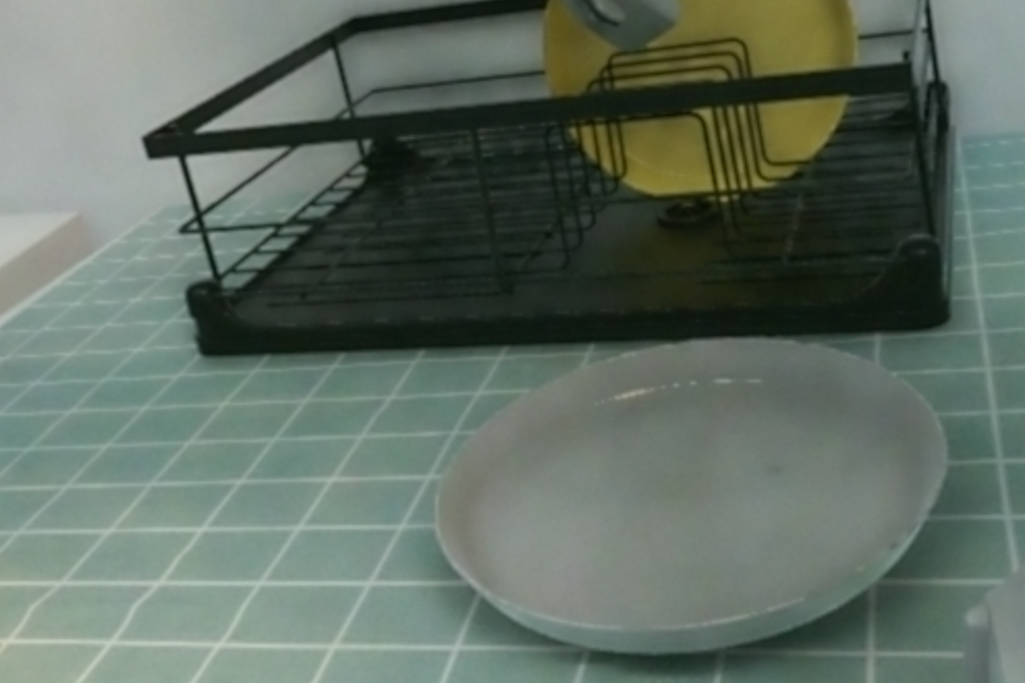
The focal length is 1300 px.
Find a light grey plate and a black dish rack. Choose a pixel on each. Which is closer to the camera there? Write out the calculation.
Light grey plate: at (808, 457), depth ~ 50.0 cm
Black dish rack: at (721, 277), depth ~ 70.6 cm
Comparison: 50.0 < 70.6
Closer: light grey plate
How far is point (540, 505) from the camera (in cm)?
51.0
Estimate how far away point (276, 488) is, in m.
0.605
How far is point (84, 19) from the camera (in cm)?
103.9
